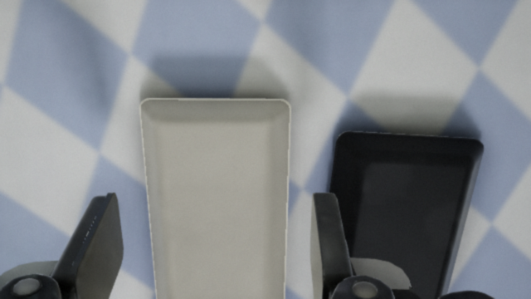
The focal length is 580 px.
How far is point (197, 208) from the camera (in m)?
0.170
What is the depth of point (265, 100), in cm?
16.5
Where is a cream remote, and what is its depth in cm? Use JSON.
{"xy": [208, 198], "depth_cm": 16.8}
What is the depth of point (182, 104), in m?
0.163
